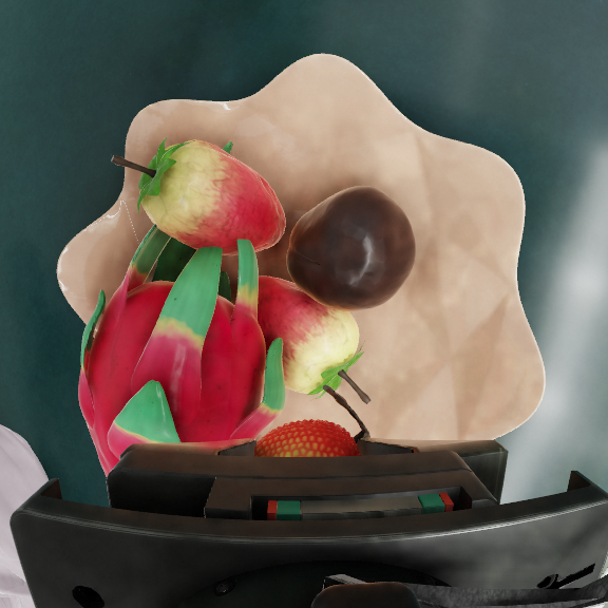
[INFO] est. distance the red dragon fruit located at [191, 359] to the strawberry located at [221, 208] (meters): 0.07
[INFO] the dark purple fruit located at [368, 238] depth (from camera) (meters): 0.18
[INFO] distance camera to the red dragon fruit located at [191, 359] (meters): 0.18
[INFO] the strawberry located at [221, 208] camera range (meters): 0.19
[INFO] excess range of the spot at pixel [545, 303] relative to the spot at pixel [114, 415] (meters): 0.06
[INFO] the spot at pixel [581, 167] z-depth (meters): 0.22
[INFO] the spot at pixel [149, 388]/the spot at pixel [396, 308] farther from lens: spot at pixel [396, 308]
